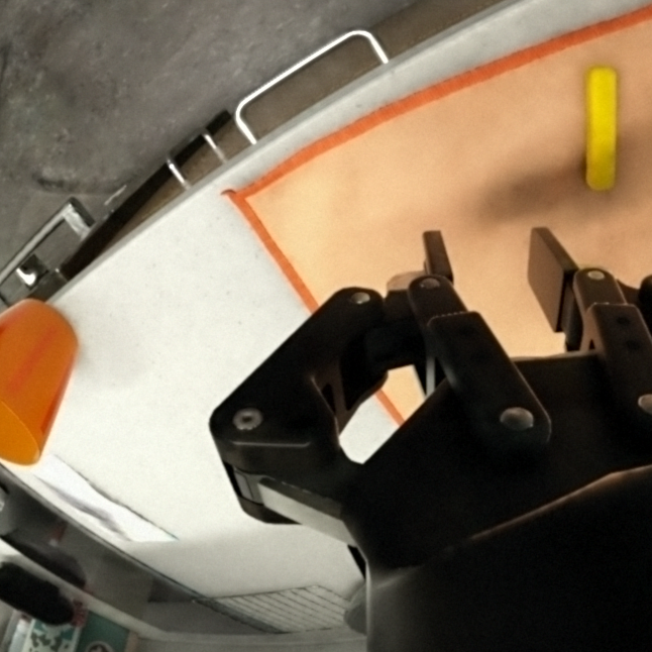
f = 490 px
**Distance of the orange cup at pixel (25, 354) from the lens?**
Close to 233 mm.

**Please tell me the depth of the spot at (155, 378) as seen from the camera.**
297 mm from the camera.

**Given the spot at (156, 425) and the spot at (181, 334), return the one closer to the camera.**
Going with the spot at (181, 334).

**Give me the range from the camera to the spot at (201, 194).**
Roughly 212 mm.

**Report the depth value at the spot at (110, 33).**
Close to 931 mm.

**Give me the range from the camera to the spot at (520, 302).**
Depth: 228 mm.

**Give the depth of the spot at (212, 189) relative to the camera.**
Its depth is about 209 mm.

